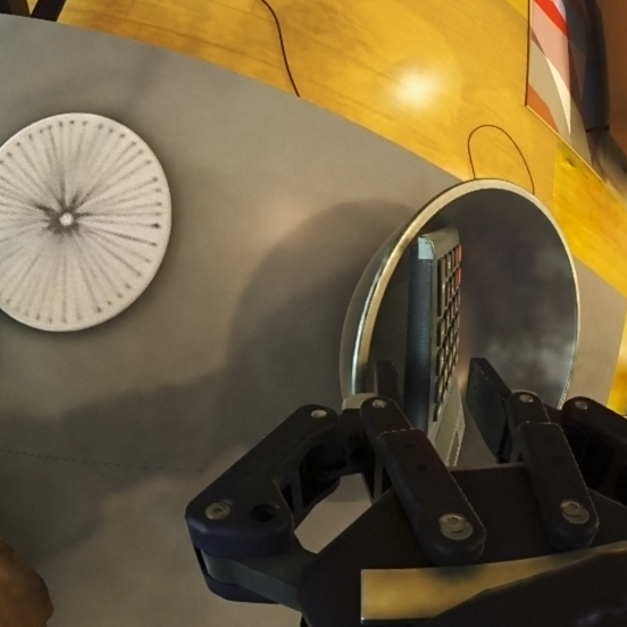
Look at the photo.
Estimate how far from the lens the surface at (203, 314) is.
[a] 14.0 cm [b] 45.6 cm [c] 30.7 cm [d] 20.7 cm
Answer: [d]
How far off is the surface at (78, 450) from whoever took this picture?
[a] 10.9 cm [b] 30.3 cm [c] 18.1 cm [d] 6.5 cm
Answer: [c]
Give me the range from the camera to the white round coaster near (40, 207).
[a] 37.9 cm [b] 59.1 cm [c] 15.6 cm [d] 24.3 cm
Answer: [c]
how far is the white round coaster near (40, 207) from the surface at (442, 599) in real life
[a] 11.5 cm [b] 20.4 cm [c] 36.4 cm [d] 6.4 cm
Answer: [b]
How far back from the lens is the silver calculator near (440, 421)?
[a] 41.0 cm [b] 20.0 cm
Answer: [b]
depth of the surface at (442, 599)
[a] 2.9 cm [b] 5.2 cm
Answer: [b]
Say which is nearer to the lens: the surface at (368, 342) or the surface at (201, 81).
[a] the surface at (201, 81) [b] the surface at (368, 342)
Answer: [b]
